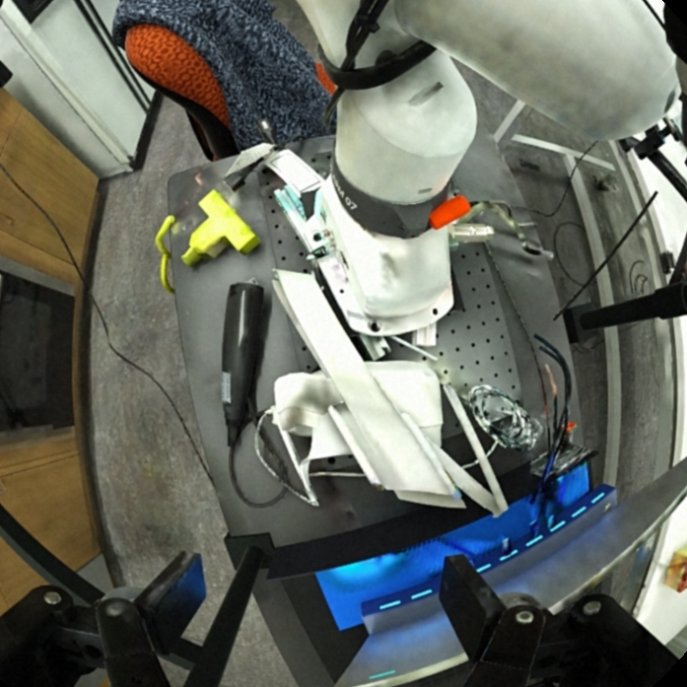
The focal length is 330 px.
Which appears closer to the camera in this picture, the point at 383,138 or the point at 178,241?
the point at 383,138

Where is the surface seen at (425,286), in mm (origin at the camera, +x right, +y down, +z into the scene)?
(86, -60, 332)

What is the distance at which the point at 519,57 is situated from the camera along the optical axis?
0.08 meters

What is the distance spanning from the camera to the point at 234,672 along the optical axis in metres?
0.99

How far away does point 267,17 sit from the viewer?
1.418ft

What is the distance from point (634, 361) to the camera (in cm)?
127.0

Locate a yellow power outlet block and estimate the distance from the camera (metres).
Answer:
(207, 235), 0.407 metres

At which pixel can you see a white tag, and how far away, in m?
[245,159], 0.372 m

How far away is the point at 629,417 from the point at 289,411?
1.85 m

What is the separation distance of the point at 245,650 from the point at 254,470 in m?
1.47

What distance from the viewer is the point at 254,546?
1.298 feet

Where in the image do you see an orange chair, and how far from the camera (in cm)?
[155, 68], 30.2 cm

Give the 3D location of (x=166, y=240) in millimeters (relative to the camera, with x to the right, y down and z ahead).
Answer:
(-738, -432, 1178)

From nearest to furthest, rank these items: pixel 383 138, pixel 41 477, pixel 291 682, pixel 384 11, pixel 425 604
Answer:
pixel 384 11, pixel 383 138, pixel 425 604, pixel 41 477, pixel 291 682

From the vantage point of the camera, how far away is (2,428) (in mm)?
564

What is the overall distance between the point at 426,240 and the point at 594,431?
5.085 feet

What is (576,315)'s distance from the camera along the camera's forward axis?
452 millimetres

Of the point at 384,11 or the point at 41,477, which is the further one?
the point at 41,477

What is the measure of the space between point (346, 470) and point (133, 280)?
4.021 feet

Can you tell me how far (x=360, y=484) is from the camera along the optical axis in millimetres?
422
